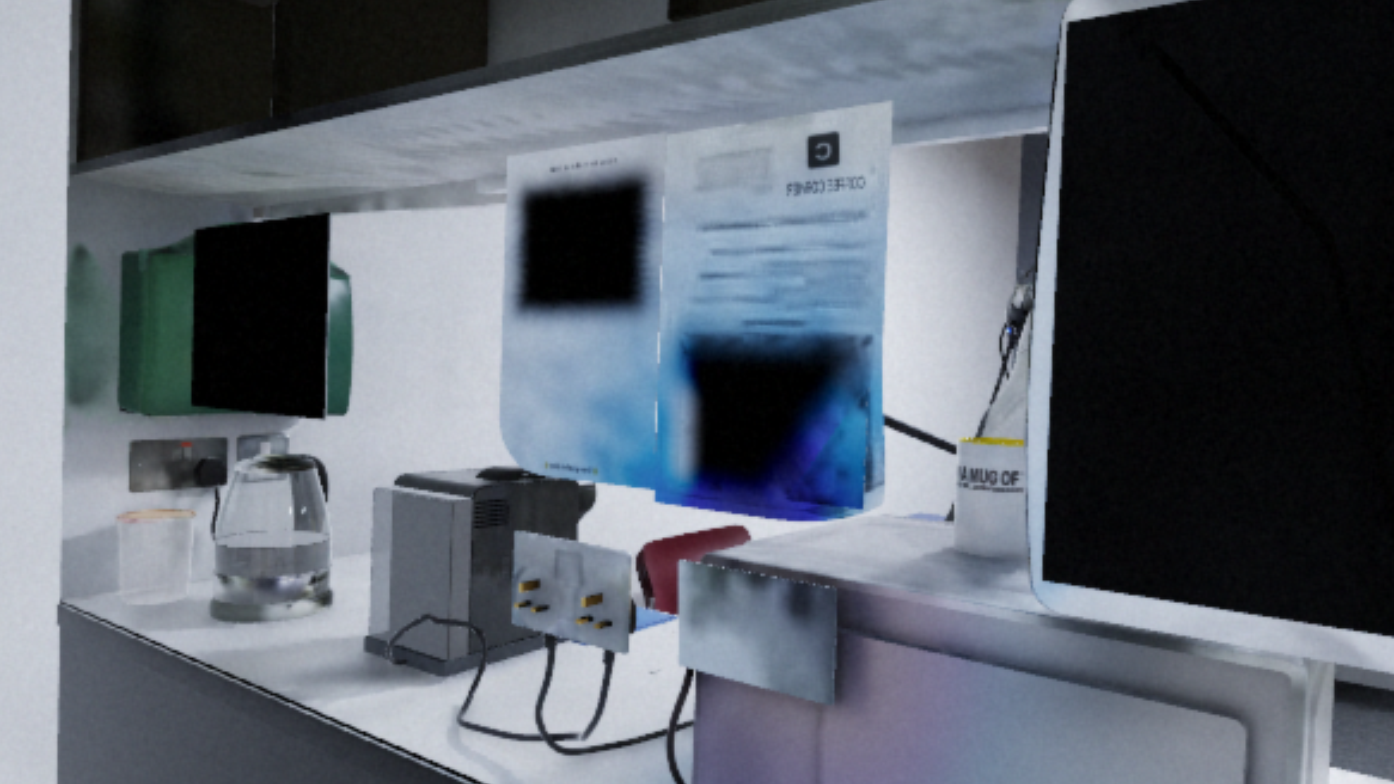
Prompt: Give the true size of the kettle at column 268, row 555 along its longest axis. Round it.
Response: 10 inches.

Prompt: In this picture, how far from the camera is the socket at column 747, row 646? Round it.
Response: 27 inches.

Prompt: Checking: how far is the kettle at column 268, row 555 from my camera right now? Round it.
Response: 53 inches.

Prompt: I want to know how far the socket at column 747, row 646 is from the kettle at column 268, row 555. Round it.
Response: 40 inches.

